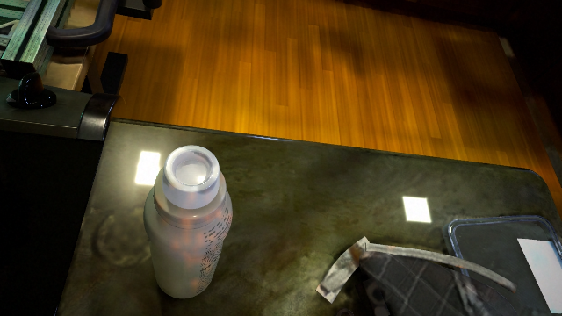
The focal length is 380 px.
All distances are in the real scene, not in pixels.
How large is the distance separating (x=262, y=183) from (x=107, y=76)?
1.198m

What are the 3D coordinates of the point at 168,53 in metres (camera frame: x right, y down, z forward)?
(-0.495, -0.460, 1.669)

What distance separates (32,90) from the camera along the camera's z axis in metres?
0.413

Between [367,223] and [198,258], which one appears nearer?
[198,258]

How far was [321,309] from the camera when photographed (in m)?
0.366

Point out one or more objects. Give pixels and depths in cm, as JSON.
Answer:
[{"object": "spray can", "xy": [171, 248], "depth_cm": 21.5}, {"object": "grey oven mitt", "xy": [416, 282], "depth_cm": 38.5}]

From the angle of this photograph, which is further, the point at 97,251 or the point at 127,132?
the point at 127,132

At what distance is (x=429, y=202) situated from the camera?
45.8 centimetres

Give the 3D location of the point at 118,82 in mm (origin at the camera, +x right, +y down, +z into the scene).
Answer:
(-597, -278, 1393)

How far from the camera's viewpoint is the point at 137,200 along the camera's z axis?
1.240 feet

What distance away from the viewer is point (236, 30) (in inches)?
72.30

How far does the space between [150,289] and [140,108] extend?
127.5 centimetres

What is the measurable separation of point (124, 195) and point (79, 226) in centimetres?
4.8

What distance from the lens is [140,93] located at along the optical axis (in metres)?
1.531

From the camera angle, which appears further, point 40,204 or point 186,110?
point 186,110

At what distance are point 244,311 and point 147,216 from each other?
0.177 m

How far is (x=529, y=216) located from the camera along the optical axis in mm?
468

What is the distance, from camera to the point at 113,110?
423 mm
